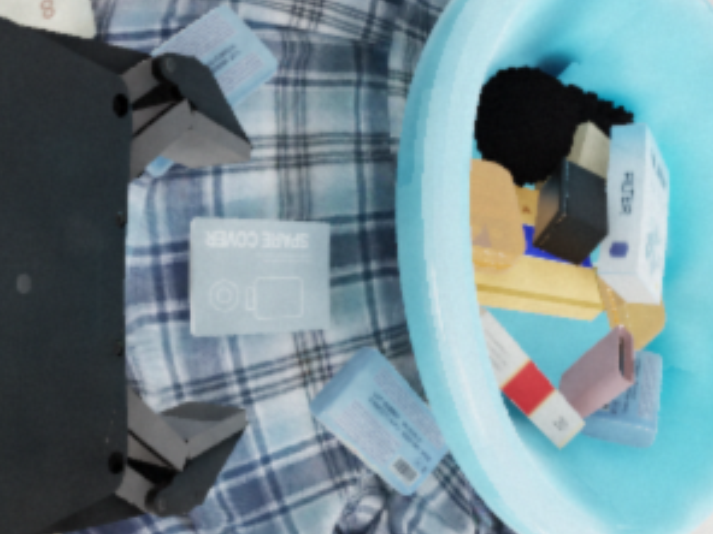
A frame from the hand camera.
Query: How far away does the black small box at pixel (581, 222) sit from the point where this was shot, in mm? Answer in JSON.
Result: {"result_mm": 182}
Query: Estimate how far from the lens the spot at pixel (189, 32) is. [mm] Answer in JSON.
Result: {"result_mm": 168}
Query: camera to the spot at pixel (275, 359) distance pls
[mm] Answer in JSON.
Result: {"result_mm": 202}
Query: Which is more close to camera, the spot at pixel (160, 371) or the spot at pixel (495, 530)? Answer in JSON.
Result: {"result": "spot at pixel (160, 371)"}
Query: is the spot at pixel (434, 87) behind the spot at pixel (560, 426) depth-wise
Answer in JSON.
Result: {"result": false}
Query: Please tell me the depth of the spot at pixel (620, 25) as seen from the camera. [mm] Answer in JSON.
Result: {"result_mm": 192}
